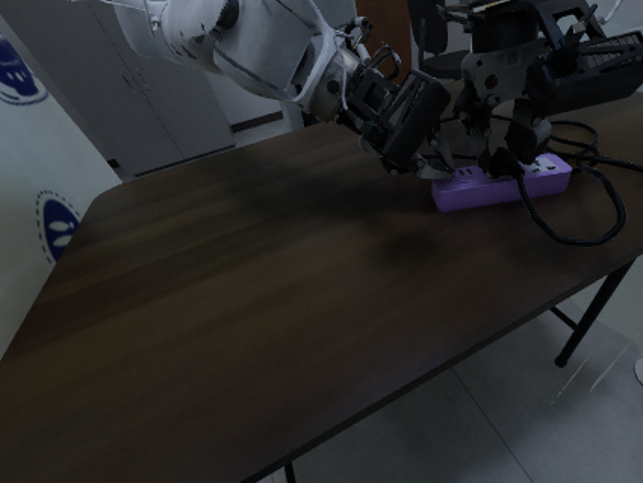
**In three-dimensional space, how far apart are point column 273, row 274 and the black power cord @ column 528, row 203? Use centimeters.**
Approximately 27.9 cm.

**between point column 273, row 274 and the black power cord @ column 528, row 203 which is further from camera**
I'd go with point column 273, row 274.

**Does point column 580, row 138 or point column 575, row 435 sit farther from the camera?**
Point column 575, row 435 is more distant.

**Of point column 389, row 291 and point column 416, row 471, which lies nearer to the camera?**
Point column 389, row 291 is closer.

